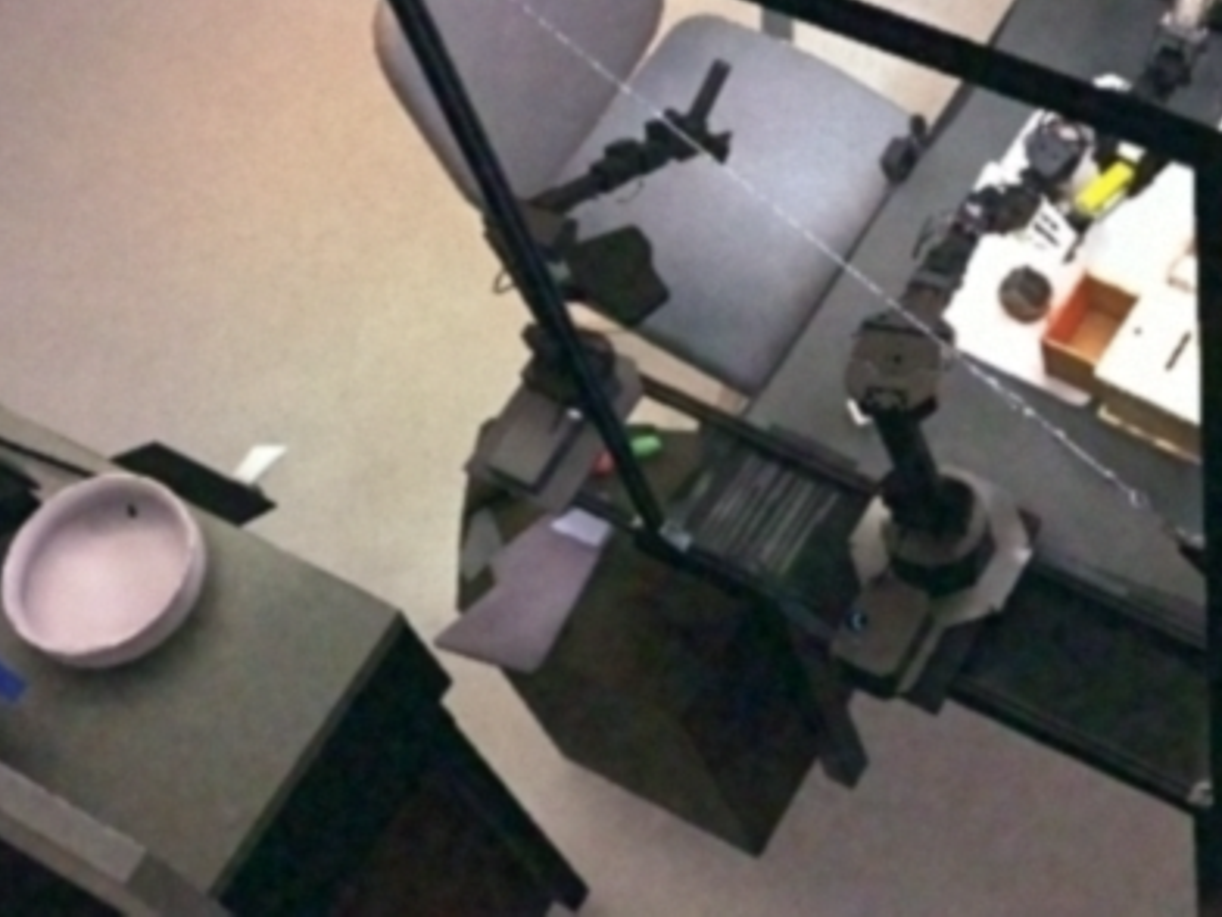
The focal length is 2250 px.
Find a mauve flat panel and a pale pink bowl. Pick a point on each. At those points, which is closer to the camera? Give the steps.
Mauve flat panel: pixel (547, 566), depth ≈ 294.8 cm
Pale pink bowl: pixel (76, 547), depth ≈ 260.7 cm
Depths: 260.7 < 294.8
Closer to the camera: pale pink bowl
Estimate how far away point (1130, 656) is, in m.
2.601
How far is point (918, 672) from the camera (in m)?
2.584
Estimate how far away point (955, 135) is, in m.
3.013
